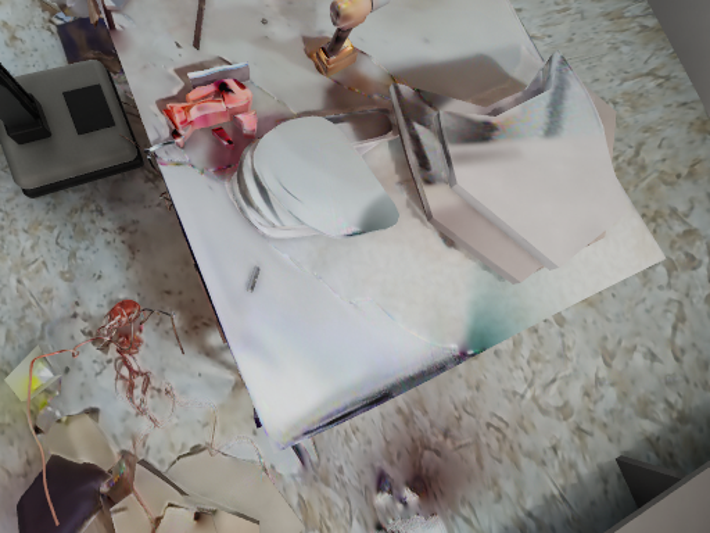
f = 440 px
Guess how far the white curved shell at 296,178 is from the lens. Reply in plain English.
Depth: 107.9 centimetres.
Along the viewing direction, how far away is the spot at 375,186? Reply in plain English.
The spot at 375,186 sits about 111.9 centimetres away.
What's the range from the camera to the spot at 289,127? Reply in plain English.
The spot at 289,127 sits about 109.9 centimetres away.
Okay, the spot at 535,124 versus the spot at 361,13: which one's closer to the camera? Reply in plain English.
I'd say the spot at 361,13.
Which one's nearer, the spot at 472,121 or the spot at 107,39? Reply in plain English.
The spot at 472,121 is the nearer one.
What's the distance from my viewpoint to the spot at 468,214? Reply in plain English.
Its depth is about 116.0 centimetres.
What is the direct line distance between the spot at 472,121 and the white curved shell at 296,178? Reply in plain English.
Roughly 49.2 centimetres.
